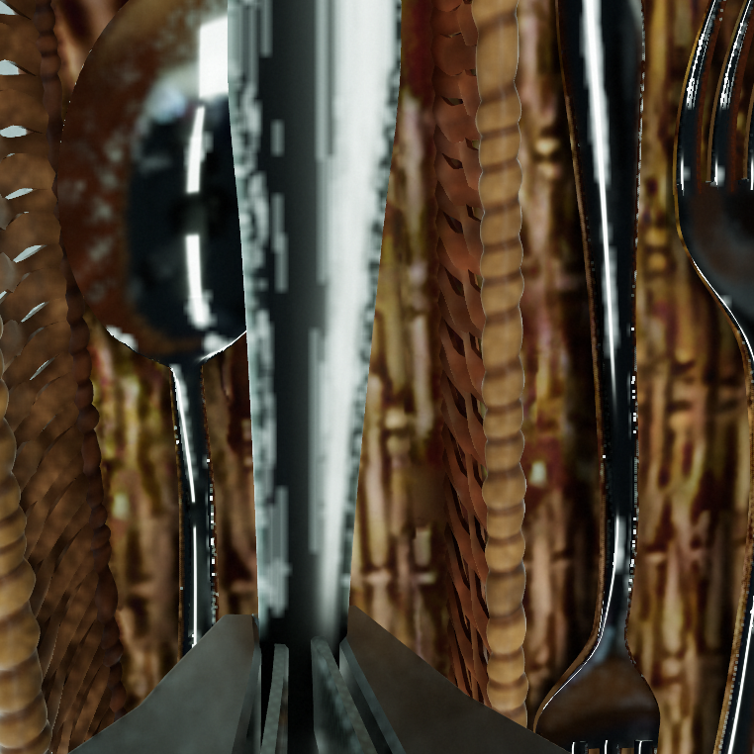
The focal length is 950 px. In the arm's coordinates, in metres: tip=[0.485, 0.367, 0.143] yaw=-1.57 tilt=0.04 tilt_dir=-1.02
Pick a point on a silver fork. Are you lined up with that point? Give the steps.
Silver fork: pixel (607, 92)
Where the gripper would land: (274, 428)
Offset right in the picture ≈ 0.056 m
Offset up in the picture ≈ 0.063 m
Picture right, in the arm's axes = (cos(yaw), sin(yaw)) = (cos(-1.57), sin(-1.57)) = (0.001, -1.000)
Picture up, in the arm's axes = (-sin(yaw), cos(yaw)) = (1.000, 0.001)
Move = offset right × picture right + offset up × picture up = 0.056 × (0.001, -1.000) + 0.063 × (1.000, 0.001) = (0.063, -0.056) m
Goal = tip + move = (0.485, 0.367) + (0.063, -0.056) = (0.548, 0.311) m
Length of the move = √(0.063² + (-0.056)²) = 0.084 m
Lined up (within 0.02 m)? 0.084 ≥ 0.02, so no
